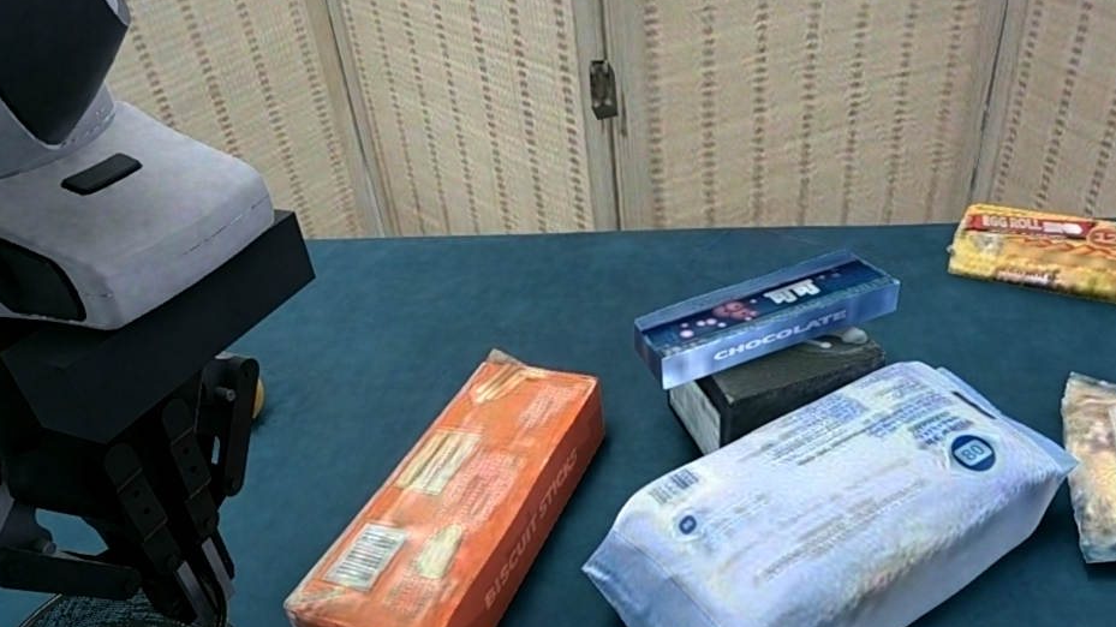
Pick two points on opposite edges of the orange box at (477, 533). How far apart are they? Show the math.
True size ~ 9.8 cm
Opposite edges: (387, 479), (529, 565)
Size in pixels = sqrt((529 - 387)**2 + (565 - 479)**2) = 166 px
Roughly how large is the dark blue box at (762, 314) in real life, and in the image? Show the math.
True size ~ 16.8 cm
Opposite edges: (640, 357), (885, 273)
Size in pixels = sqrt((885 - 640)**2 + (357 - 273)**2) = 259 px
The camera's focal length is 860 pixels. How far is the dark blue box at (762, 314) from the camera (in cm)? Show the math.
Distance = focal length * true size / size in pixels = 860 * 16.8 / 259 = 55.8 cm
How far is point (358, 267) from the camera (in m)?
0.834
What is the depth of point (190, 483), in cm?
33.7
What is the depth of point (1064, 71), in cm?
94.0
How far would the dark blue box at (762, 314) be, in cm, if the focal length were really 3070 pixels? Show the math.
Distance = focal length * true size / size in pixels = 3070 * 16.8 / 259 = 199.1 cm
